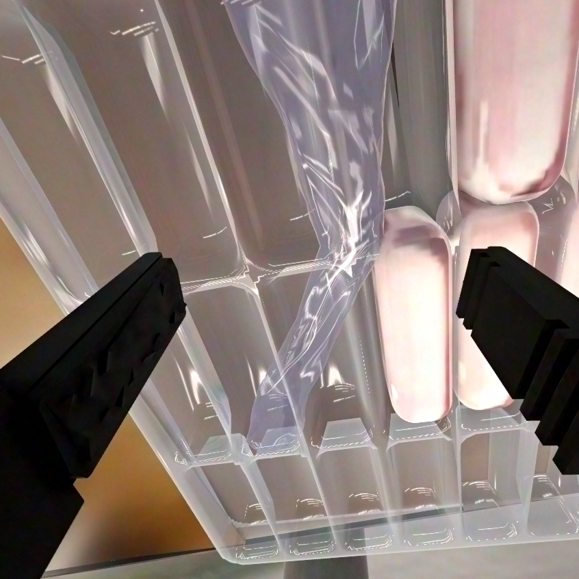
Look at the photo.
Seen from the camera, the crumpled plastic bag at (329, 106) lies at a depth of 4 inches.
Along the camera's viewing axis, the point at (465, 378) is 6 inches out.
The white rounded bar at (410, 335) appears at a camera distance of 5 inches.
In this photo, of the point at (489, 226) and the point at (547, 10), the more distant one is the point at (489, 226).
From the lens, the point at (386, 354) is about 6 inches away.
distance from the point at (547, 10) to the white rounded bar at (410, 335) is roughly 4 inches
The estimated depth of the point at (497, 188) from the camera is 4 inches.
